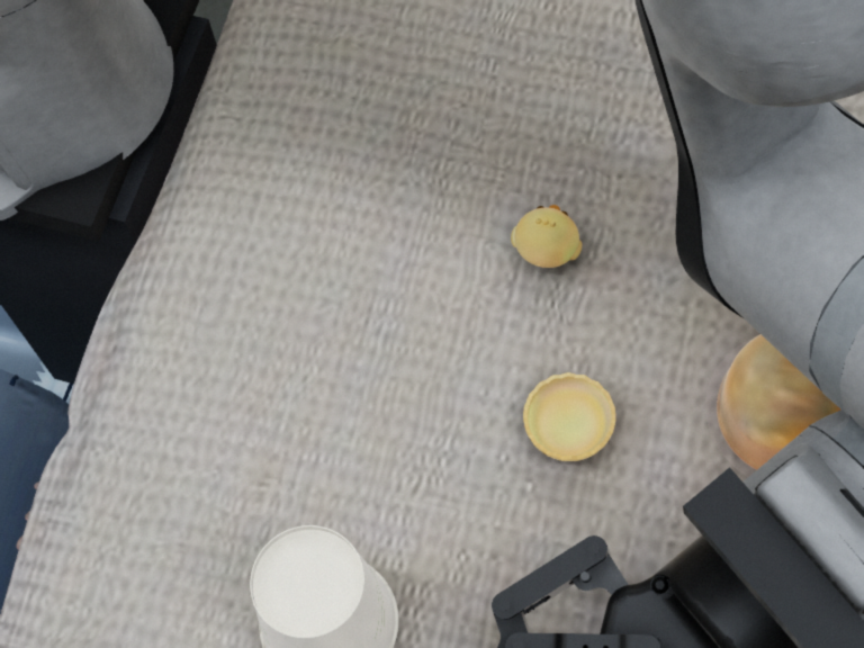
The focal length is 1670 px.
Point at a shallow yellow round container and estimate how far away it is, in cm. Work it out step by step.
Location: (578, 426)
Opposite edges: (523, 416), (615, 416)
Span in pixels = 615 - 523 = 92 px
Actual span ~ 4.7 cm
Depth = focal length * actual span / span in pixels = 1670 * 4.7 / 92 = 85.3 cm
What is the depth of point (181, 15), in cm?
97.4
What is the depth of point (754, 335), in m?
0.887
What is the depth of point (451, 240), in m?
0.920
